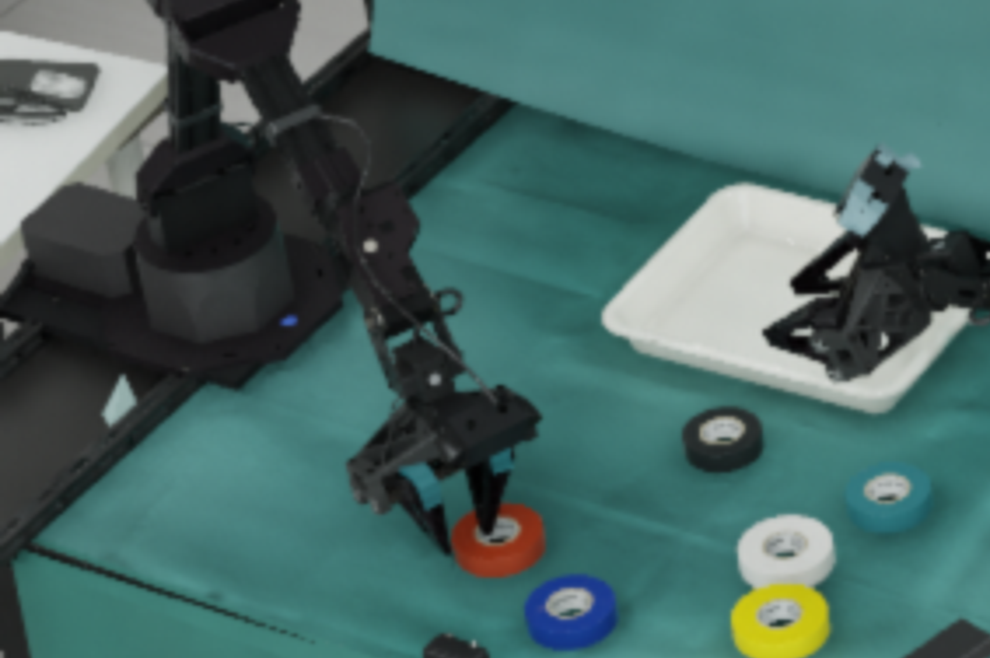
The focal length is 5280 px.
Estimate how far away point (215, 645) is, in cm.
426.9
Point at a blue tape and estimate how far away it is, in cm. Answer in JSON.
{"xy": [599, 621], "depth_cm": 417.9}
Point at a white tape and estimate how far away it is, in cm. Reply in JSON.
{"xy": [760, 537], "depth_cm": 424.5}
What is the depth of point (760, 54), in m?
4.655
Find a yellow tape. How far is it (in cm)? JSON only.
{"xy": [781, 603], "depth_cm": 417.8}
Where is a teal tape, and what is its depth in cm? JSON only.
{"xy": [872, 484], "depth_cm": 429.0}
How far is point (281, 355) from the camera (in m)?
4.516
